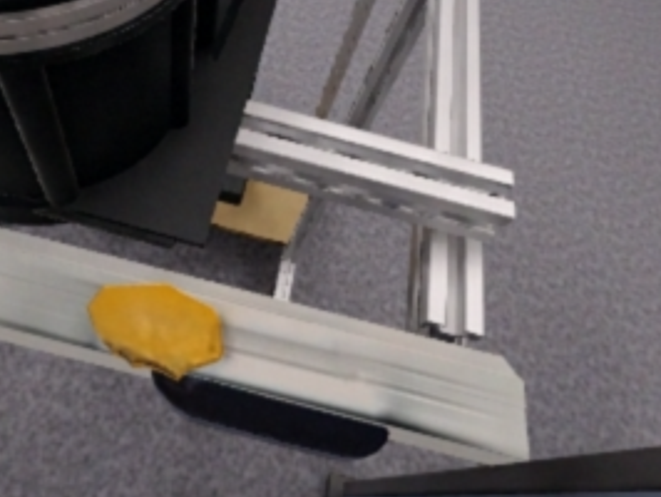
<question>Range to the point at 1,433? (Unit: mm) Just the number.</question>
<answer>624</answer>
<question>what is distance between the point at 490,284 and the point at 580,304
(Unit: mm) Just the number.</question>
<answer>150</answer>
<question>How much is the distance from the point at 465,182 to the point at 1,433? (Unit: mm) Just the number.</question>
<answer>669</answer>
<question>In this photo, does the point at 36,197 lie less than 70 mm from the point the shot was taken from? Answer yes or no.</question>
<answer>no</answer>
<question>What's the z-distance of the point at 209,55 from the camera? (Unit: mm) Just the number.</question>
<answer>173</answer>
